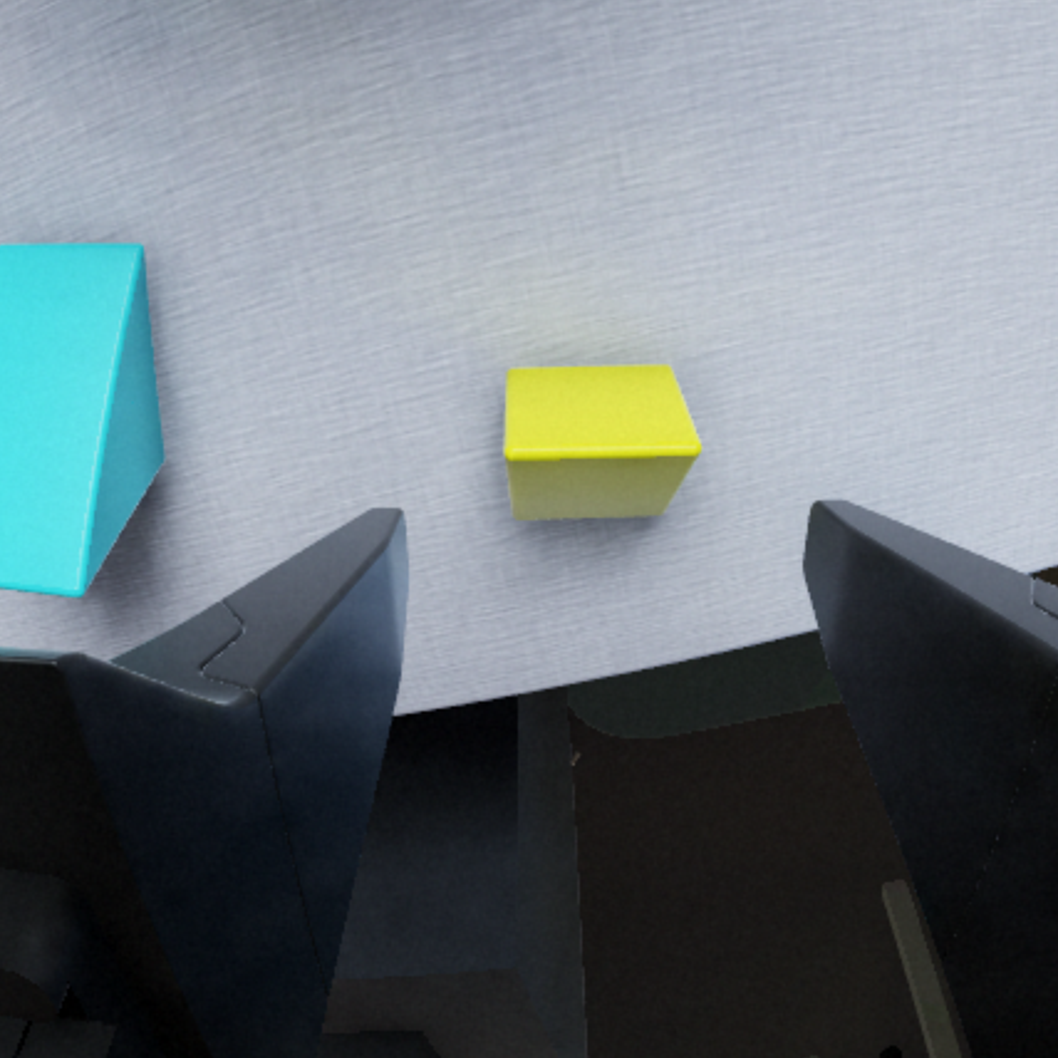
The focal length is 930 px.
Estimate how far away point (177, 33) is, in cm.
12.4
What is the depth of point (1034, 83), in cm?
12.4
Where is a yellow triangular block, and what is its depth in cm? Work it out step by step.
Location: (618, 444)
Edges: (505, 444), (698, 439)
Span in the image = √((698 − 505)² + (444 − 439)²) = 193 px
Physical span ≈ 2.7 cm
Depth = focal length × physical span ÷ span in the image = 930 × 2.7 ÷ 193 = 13.0 cm
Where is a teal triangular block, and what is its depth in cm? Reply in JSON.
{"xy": [75, 367], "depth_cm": 13.3}
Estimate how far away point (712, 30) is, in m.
0.123
